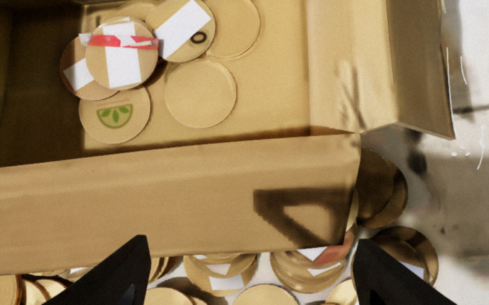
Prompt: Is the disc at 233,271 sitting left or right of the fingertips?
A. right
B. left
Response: B

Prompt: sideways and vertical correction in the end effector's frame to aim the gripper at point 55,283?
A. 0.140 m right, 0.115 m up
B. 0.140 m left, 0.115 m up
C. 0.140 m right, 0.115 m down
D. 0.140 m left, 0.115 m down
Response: D

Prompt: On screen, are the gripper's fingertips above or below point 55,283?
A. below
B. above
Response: B

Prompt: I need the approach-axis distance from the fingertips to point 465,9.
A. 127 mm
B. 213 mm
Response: B

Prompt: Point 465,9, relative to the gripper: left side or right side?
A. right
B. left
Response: A

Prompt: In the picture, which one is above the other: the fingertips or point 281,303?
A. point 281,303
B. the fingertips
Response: B

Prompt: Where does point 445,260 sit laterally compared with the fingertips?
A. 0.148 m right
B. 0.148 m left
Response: A

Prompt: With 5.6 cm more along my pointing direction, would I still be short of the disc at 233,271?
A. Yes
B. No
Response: A

